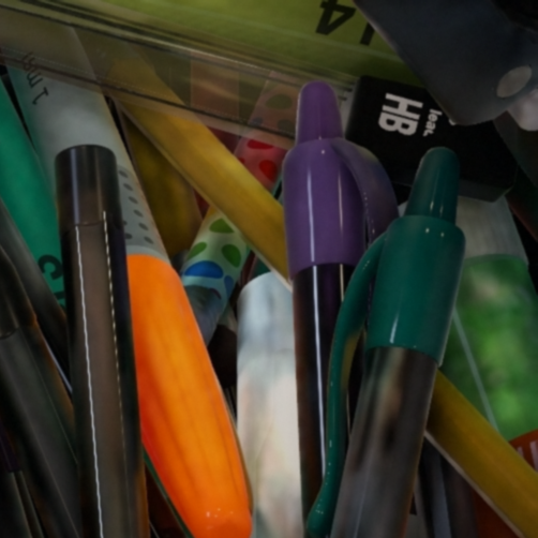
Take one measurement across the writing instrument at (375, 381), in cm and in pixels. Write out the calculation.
Physical size ≈ 1.3 cm
Endpoints: (329, 371), (431, 393)
Apparent size = sqrt((431 - 329)^2 + (393 - 371)^2) = 104 px
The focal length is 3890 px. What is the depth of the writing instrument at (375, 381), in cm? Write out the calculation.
Distance = focal length * physical size / apparent size = 3890 * 1.3 / 104 = 48.6 cm
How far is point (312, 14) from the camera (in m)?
0.538
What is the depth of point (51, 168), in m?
0.526
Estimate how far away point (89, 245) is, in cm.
47.7
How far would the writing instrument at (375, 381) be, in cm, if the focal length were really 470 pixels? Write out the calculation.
Distance = focal length * physical size / apparent size = 470 * 1.3 / 104 = 5.9 cm
